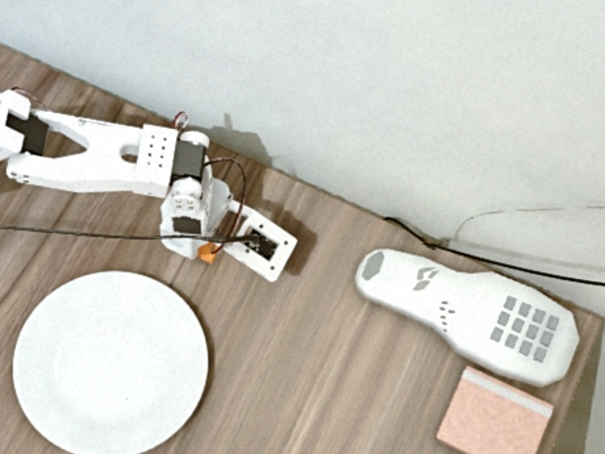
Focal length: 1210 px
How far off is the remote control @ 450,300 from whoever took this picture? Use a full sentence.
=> The distance from the camera to the remote control @ 450,300 comes out to 1121 millimeters.
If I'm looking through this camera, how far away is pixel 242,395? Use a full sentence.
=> From the viewpoint of this photo, pixel 242,395 is 1091 millimeters away.
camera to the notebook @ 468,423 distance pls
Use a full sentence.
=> The notebook @ 468,423 lies at roughly 1087 millimeters from the camera.
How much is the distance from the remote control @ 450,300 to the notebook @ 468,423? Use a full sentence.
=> The straight-line distance between the remote control @ 450,300 and the notebook @ 468,423 is 113 millimeters.
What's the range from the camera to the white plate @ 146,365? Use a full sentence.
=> The picture puts the white plate @ 146,365 at a depth of 1090 millimeters.
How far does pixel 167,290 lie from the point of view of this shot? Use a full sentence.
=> In camera coordinates, pixel 167,290 has a depth of 1106 millimeters.
